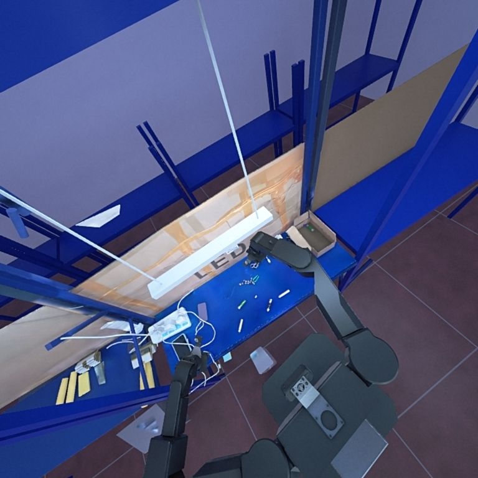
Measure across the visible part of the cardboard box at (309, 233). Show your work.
Actual size ≈ 25.0 cm
Opposite edges: (294, 219), (327, 250)
Size in the image = sqrt((327 - 294)^2 + (250 - 219)^2) = 45 px
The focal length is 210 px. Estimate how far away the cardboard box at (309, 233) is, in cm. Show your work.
Distance = focal length * actual size / size in the image = 210 * 25.0 / 45 = 116.7 cm
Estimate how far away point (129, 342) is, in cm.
119.1
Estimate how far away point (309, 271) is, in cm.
78.0
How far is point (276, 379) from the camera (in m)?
1.392
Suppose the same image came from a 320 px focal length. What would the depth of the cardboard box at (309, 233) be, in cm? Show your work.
Distance = focal length * actual size / size in the image = 320 * 25.0 / 45 = 177.8 cm
